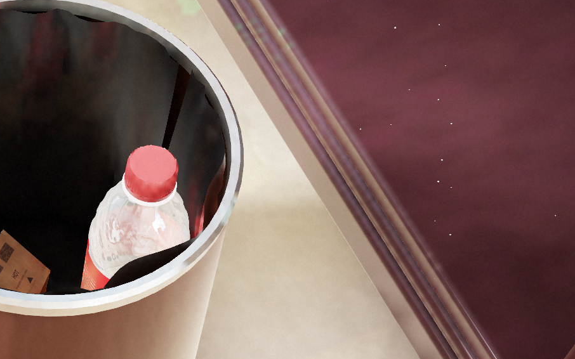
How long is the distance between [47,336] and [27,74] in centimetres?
20.6

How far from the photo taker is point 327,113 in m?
1.355

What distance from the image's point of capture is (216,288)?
1354mm

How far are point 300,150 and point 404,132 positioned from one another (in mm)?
96

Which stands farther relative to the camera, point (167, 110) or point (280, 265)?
point (280, 265)

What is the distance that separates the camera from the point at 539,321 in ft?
4.100

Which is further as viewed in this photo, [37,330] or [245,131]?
[245,131]

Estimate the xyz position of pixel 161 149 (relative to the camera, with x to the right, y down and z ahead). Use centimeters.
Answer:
(-7.4, -1.8, 114.5)

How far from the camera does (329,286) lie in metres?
1.359

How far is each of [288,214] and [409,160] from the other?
11.6 cm

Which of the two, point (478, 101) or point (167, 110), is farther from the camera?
point (478, 101)

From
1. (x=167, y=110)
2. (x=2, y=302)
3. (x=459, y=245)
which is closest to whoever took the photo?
(x=2, y=302)

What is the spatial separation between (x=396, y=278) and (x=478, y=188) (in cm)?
8.2

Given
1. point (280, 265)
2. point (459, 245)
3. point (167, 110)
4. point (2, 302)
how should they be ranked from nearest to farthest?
point (2, 302) < point (167, 110) < point (459, 245) < point (280, 265)

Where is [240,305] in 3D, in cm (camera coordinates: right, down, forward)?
(-3.3, 8.7, 134.7)

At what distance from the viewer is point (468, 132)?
1336 mm

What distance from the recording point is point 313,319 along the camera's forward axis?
1.343m

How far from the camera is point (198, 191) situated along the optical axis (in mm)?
1196

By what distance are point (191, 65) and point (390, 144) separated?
8.34 inches

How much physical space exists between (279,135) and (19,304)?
1.393 ft

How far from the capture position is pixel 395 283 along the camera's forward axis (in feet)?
4.308

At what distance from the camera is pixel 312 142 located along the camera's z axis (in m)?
1.375

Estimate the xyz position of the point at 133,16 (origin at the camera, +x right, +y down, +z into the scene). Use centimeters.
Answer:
(-9.3, -9.9, 117.5)
